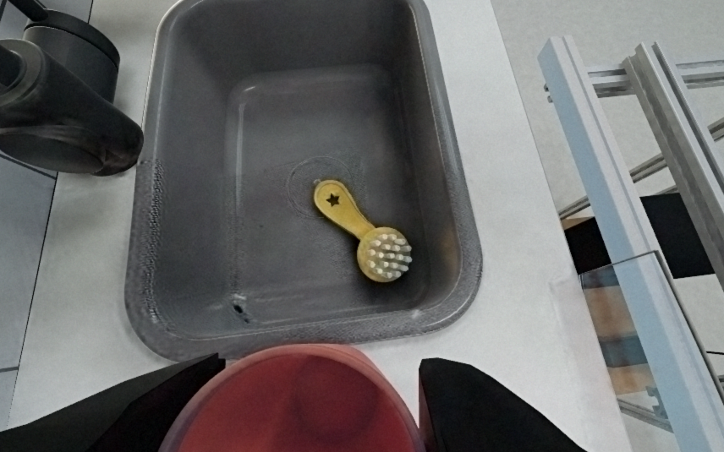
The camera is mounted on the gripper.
1. How far does the yellow brush located at 391,264 lie from the point of view of this shot? A rough figure will do.
around 19 centimeters
2. Find the depth of the point at 248,53. A rough figure will do.
around 24 centimeters
3. Is the separation between the point at 121,10 and the camera under 40 centimeters?
yes
4. Please tell me whether the point at 425,127 or the point at 205,433 is farther from the camera.
the point at 425,127
5. The point at 190,33 — depth? A rough figure will do.
around 21 centimeters
6. Report the depth value at the point at 10,123. A rough figure will do.
around 12 centimeters
7. I want to know how far the point at 161,253 is from the camera. A rough figure will do.
around 15 centimeters
8. Straight-line distance, the yellow brush located at 391,264 to the point at 190,33? A rough figure will do.
around 21 centimeters
